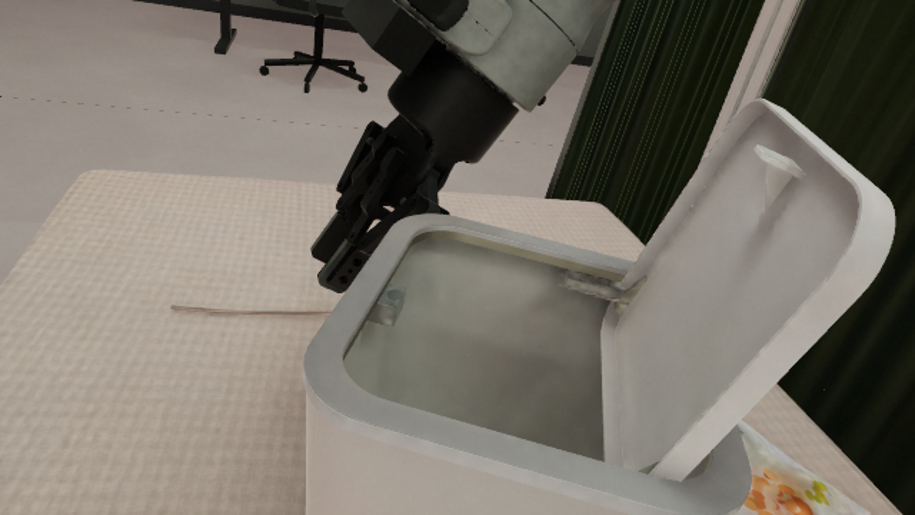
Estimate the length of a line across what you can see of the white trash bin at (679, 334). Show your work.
Physical size: about 15.2 cm
Edges: (334, 306), (848, 306)
Apparent size = 848 - 334 = 514 px
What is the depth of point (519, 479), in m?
0.159
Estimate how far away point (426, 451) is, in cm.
16.1
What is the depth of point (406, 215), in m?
0.336
